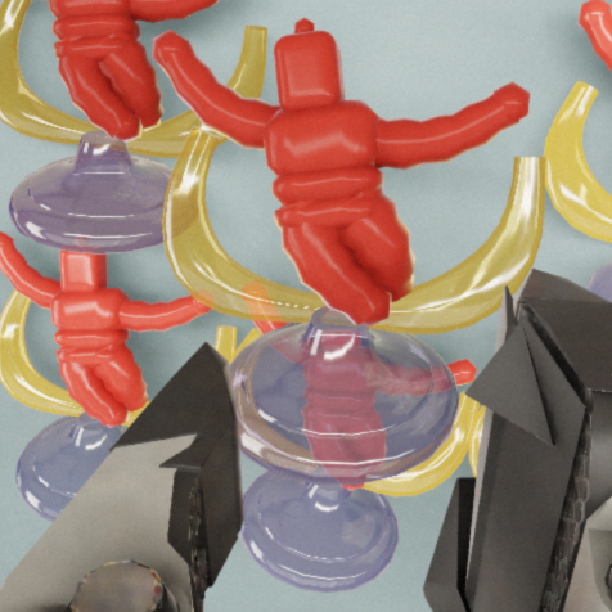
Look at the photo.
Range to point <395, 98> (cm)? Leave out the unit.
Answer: 16.8
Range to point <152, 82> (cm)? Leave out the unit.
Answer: 15.8
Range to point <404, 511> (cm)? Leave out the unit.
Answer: 20.8
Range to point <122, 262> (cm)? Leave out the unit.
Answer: 19.6
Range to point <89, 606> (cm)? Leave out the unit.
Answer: 7.1
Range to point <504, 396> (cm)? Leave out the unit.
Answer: 9.0
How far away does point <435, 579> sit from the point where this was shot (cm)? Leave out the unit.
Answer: 12.5
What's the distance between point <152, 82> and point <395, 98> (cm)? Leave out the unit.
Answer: 4.9
